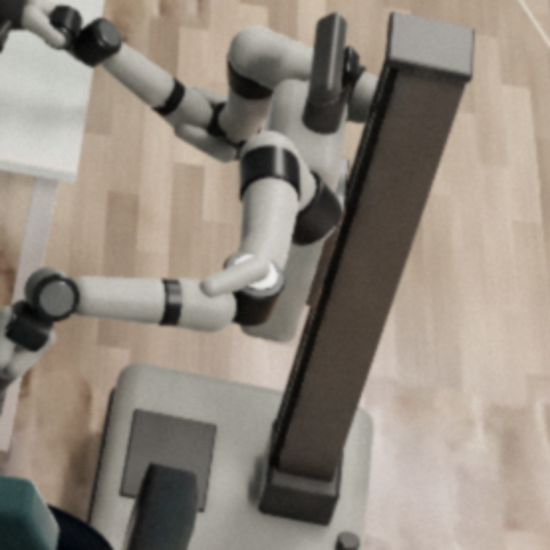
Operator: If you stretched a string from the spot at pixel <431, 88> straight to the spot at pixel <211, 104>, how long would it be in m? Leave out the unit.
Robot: 0.61
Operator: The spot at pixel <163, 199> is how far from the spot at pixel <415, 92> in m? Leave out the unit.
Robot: 1.52
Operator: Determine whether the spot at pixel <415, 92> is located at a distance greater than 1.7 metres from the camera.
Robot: Yes.
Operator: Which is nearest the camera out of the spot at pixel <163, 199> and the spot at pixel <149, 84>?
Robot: spot at pixel <149, 84>
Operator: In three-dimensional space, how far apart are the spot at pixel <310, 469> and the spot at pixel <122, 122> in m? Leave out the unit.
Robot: 1.24
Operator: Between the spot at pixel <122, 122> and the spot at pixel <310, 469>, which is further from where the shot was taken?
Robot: spot at pixel <122, 122>
